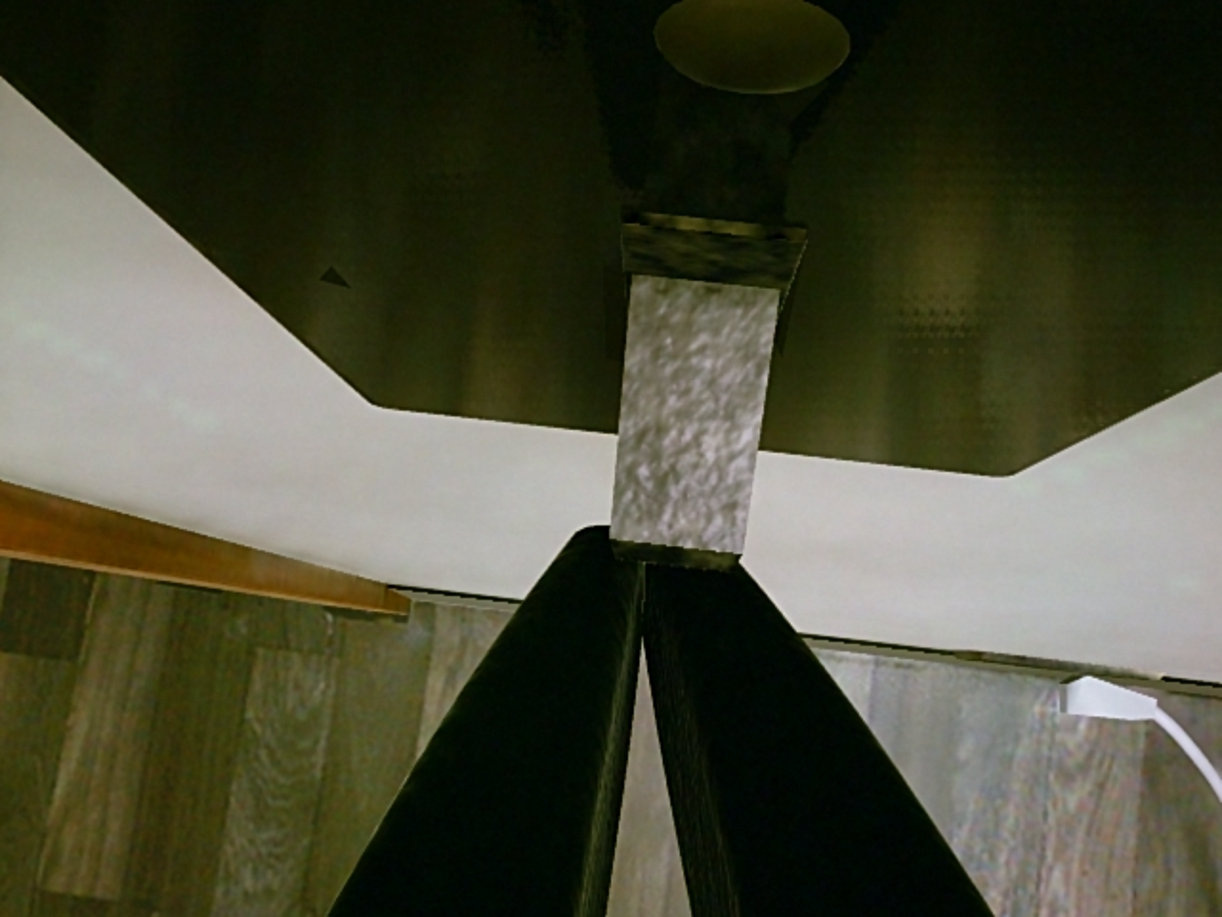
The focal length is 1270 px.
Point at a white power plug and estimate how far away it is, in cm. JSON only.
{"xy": [1110, 700], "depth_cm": 79.0}
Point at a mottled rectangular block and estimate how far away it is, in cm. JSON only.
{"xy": [711, 425], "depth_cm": 7.0}
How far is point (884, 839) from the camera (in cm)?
6.3
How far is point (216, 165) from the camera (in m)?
0.063
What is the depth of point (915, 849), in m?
0.063
